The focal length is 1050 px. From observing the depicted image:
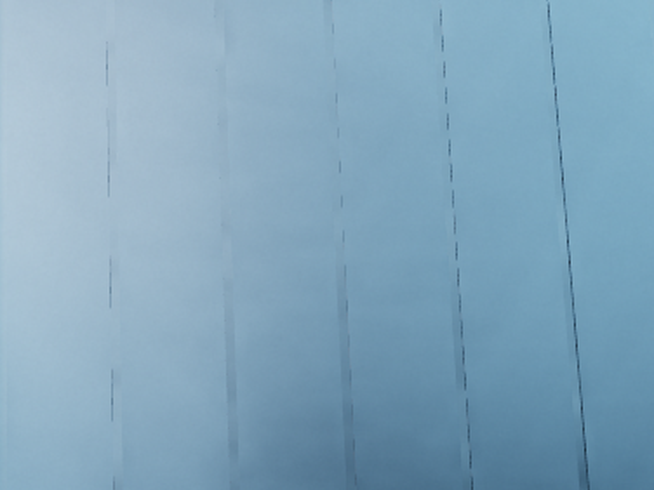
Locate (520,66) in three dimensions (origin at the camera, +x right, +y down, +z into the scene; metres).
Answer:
(0.017, -0.016, 0.093)

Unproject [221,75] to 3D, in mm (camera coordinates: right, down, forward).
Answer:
(-9, -15, 91)

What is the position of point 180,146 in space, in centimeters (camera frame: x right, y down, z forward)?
(-1.3, -0.8, 8.9)

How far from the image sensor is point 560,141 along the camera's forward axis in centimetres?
9.2

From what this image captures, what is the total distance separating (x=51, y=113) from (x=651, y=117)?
2.04 inches

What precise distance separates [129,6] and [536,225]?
0.040 m

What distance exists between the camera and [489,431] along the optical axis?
88 mm

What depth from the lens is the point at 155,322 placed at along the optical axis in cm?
8.7

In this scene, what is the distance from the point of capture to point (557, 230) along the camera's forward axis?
9.1cm

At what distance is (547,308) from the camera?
9.0 centimetres

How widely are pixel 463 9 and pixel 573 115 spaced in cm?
1.3

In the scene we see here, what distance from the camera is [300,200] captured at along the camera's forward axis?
8.9 cm

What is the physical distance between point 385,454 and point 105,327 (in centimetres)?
2.5

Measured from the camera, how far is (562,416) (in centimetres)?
8.9

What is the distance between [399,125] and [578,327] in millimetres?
23

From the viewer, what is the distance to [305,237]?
89mm

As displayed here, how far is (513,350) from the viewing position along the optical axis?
8.9 centimetres
